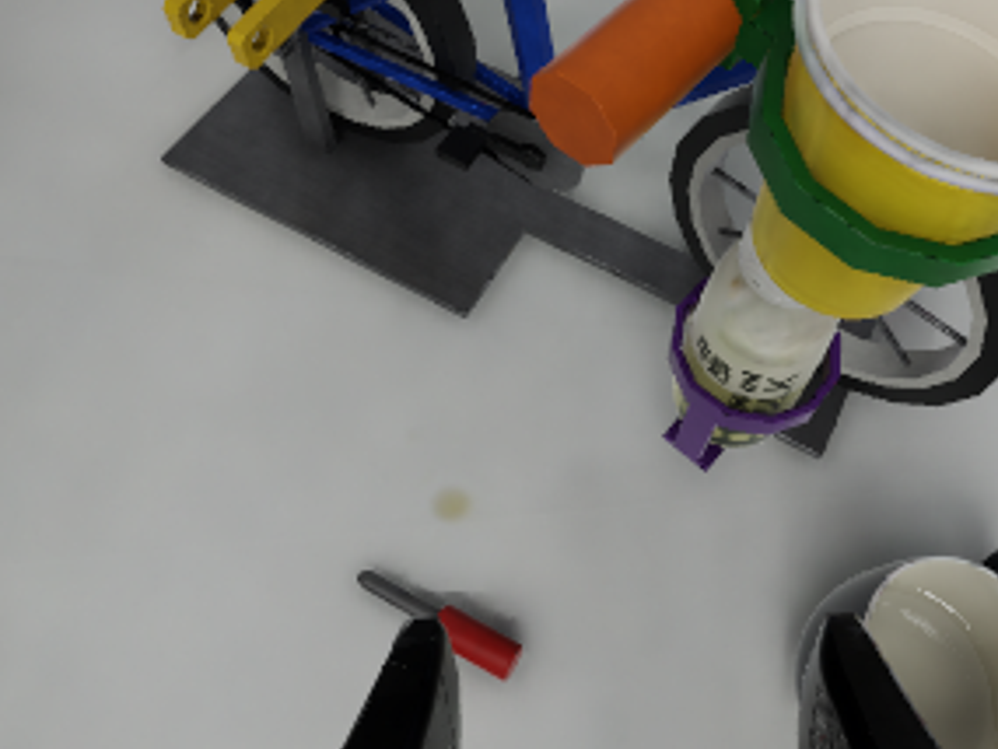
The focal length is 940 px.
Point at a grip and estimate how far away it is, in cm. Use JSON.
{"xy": [614, 78], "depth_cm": 19.7}
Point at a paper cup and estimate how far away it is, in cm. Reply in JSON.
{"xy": [982, 12], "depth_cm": 22.2}
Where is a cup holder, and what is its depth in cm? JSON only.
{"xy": [789, 183], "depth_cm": 20.4}
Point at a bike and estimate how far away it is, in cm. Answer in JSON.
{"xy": [372, 152], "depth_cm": 55.6}
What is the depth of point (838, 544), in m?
0.464
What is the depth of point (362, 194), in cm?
54.0
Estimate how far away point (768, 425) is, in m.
0.383
